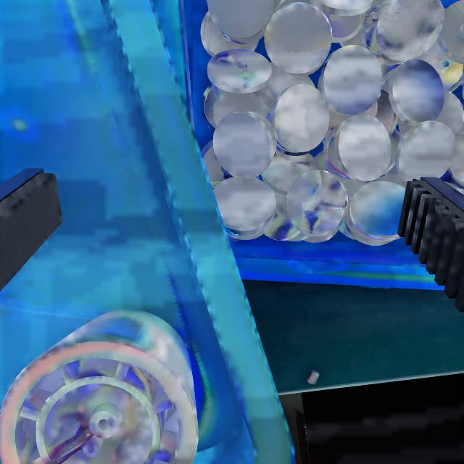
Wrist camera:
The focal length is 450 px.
fingertips to the round disc at (427, 98) (meters): 0.167
lateral correction for the surface at (365, 322) (meters; positive means left): -0.078
distance from camera to the surface at (365, 322) (meters): 0.264
forward distance from the gripper tips along the gripper's axis to the surface at (246, 105) (meters): 0.147
gripper lateral delta to the surface at (246, 105) (meters; count left as positive): -0.006
